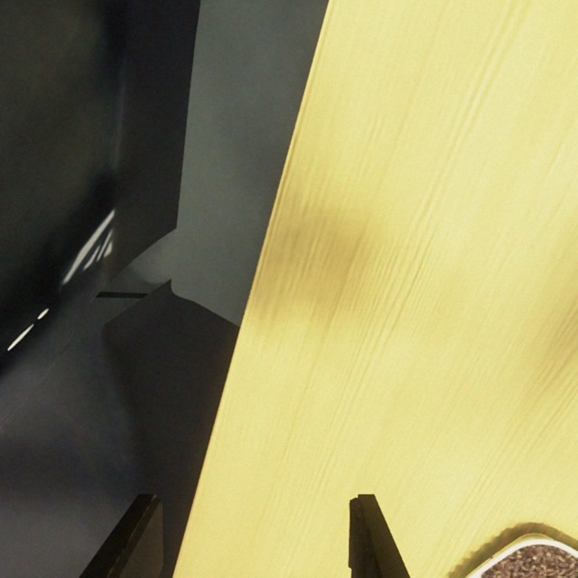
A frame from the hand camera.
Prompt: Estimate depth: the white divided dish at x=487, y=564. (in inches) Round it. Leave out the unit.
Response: 16

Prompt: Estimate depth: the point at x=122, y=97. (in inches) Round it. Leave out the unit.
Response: 31

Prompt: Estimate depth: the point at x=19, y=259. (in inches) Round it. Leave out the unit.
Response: 25

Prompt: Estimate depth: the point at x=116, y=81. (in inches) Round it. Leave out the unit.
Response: 30

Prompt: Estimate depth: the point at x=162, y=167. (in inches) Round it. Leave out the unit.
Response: 40

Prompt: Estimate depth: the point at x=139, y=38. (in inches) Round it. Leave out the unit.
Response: 32

